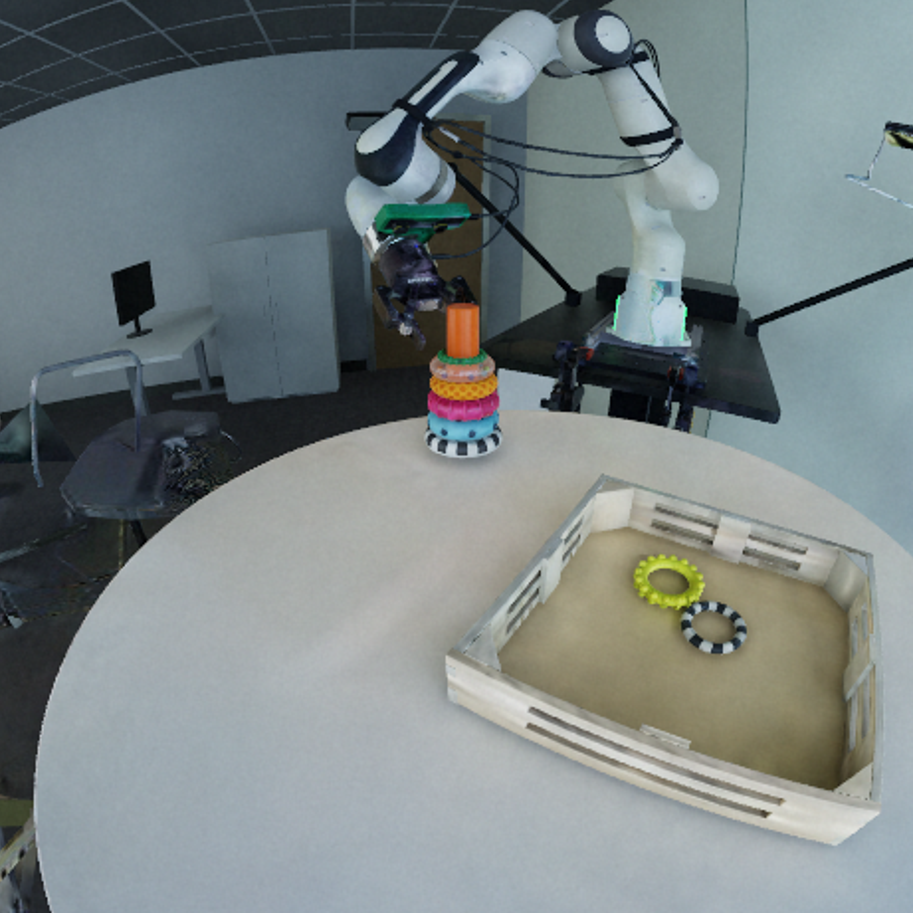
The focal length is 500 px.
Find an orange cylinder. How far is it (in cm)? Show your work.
Location: (468, 327)
Edge pixels: (463, 303), (463, 358)
Span in the image = 358 − 303 = 55 px
Physical span ≈ 6.8 cm
Distance from the camera = focal length × physical span / span in the image = 500 × 6.8 / 55 = 61.8 cm
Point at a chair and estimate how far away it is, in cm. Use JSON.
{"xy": [129, 458], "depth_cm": 127.0}
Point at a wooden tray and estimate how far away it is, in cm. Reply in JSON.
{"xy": [713, 737], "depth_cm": 28.9}
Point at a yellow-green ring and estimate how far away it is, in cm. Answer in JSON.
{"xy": [660, 601], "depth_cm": 40.9}
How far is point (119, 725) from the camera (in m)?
0.264
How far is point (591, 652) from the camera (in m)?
0.369
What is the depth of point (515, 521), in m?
0.535
